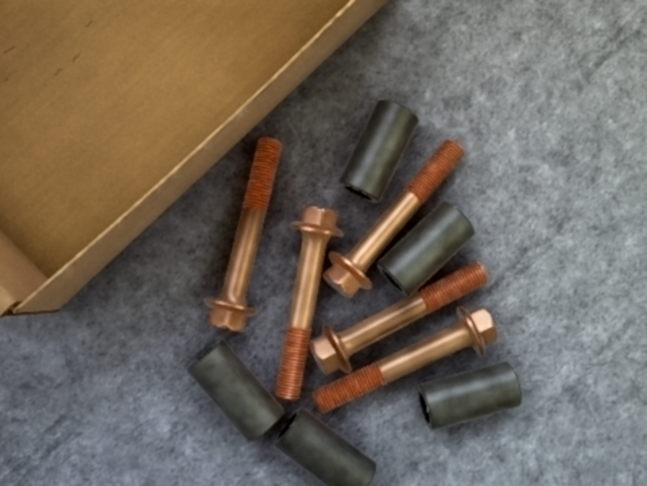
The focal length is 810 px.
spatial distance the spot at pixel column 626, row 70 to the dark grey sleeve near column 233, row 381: 201 mm.
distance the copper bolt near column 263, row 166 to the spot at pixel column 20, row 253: 96 mm.
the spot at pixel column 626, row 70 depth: 330 mm.
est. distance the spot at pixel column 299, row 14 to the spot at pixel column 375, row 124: 55 mm.
